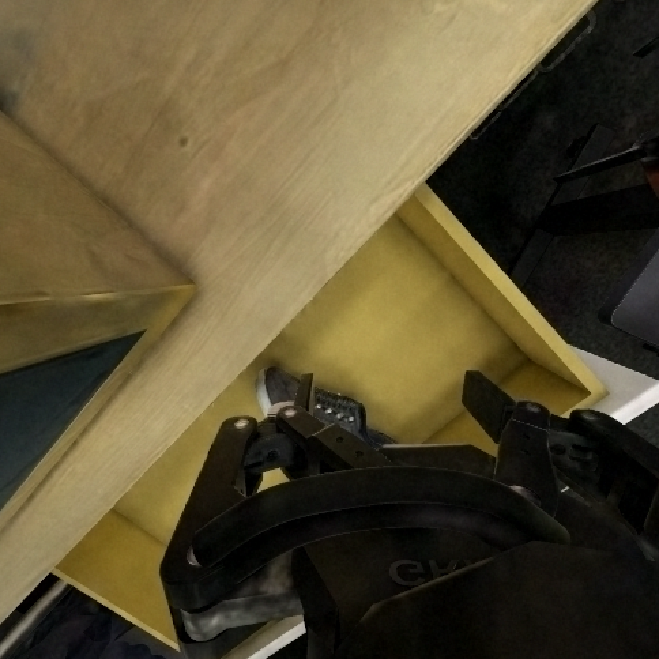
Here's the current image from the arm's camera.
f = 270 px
range to the point at (x=155, y=394): 23.2 cm
range to the point at (x=330, y=146): 17.7 cm
range to the point at (x=192, y=2): 16.2 cm
range to the point at (x=524, y=275): 91.6 cm
